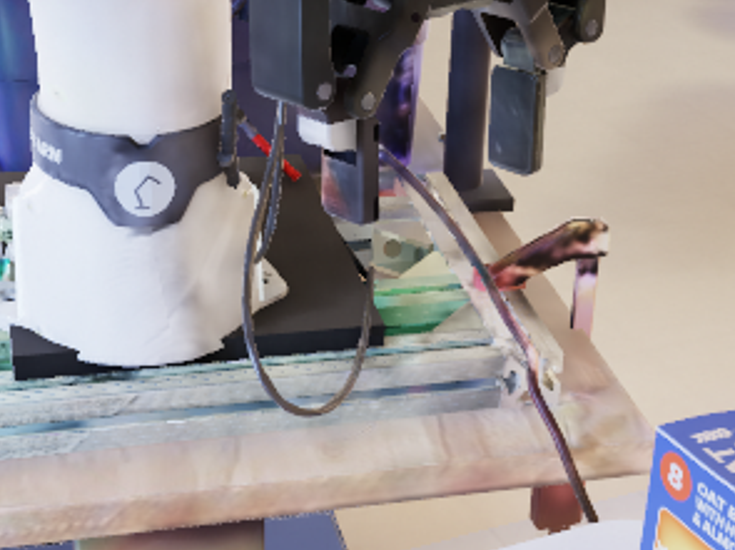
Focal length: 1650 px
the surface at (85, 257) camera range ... 953 millimeters
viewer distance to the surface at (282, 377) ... 984 millimeters
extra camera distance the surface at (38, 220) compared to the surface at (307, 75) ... 461 millimeters
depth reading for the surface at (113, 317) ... 961 millimeters
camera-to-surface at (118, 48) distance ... 893 millimeters
